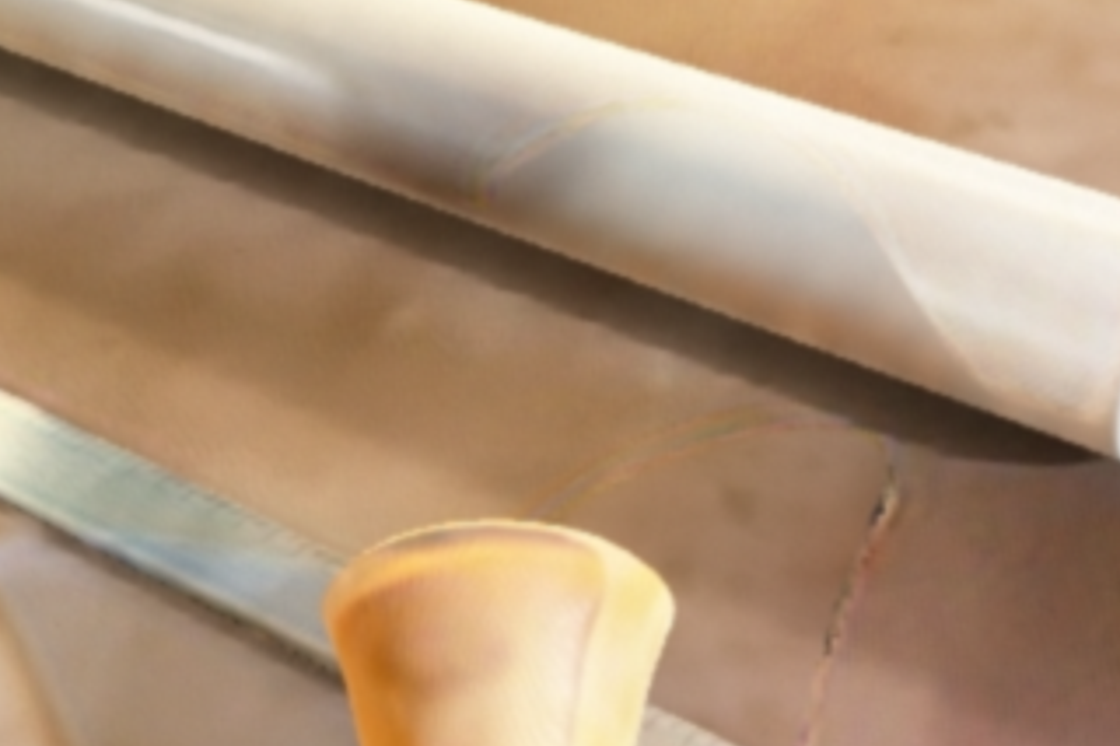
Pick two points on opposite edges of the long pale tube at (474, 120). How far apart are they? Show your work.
Real span: about 5.8 cm
Opposite edges: (445, 209), (510, 14)
Apparent span = sqrt((510 - 445)^2 + (209 - 14)^2) = 206 px
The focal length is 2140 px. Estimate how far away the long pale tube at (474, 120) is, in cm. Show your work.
Depth = focal length * real span / apparent span = 2140 * 5.8 / 206 = 60.3 cm
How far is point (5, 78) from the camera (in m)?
0.720
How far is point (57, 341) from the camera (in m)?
0.627
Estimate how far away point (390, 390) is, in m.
0.591
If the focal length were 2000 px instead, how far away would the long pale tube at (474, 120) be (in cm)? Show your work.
Depth = focal length * real span / apparent span = 2000 * 5.8 / 206 = 56.3 cm
